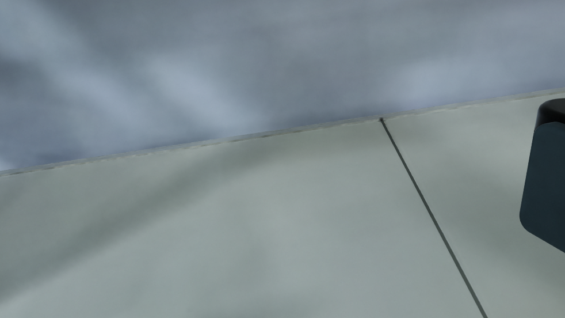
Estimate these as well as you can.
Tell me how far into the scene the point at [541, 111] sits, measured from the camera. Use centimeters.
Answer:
The depth is 9 cm.
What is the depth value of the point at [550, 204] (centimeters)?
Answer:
The point at [550, 204] sits about 9 cm away.
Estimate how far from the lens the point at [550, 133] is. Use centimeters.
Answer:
The camera is 9 cm from the point at [550, 133].
